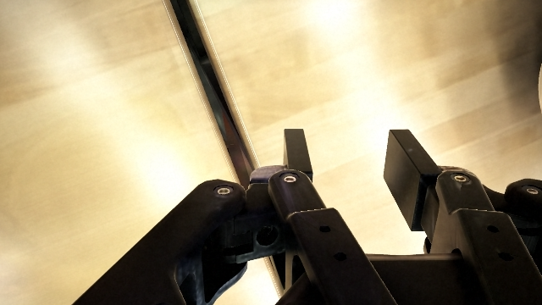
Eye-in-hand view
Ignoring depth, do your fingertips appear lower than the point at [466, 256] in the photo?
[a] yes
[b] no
b
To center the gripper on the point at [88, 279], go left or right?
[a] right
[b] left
b
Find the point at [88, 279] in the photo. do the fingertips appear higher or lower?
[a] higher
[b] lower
a
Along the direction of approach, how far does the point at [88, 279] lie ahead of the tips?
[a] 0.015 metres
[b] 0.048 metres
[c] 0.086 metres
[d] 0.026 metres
c
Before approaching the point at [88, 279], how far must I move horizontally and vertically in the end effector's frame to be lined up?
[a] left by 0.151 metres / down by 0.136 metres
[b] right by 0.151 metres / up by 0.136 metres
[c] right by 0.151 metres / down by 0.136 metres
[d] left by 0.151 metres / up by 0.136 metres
a
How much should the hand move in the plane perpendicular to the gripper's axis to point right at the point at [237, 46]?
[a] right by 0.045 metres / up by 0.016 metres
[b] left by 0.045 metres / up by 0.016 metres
b
